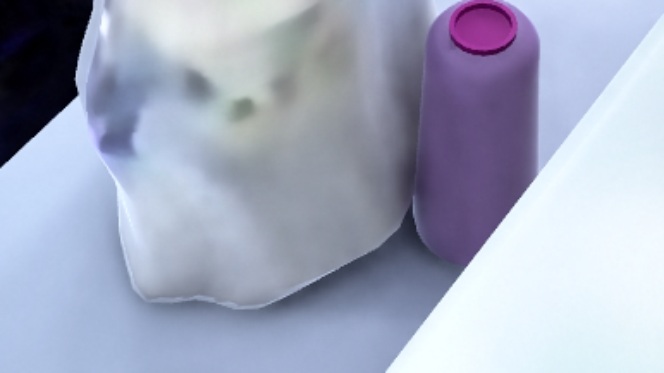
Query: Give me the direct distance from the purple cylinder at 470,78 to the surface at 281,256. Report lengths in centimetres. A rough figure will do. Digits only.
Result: 12
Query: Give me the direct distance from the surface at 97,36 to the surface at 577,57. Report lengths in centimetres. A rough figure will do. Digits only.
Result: 28
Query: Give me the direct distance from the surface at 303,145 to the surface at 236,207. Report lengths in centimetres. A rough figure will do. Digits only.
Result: 4
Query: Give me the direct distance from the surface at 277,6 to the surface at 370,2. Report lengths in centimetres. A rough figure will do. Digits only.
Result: 4
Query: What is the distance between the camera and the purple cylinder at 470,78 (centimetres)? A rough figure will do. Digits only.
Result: 46
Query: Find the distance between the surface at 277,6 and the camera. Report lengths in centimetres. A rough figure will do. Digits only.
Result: 43
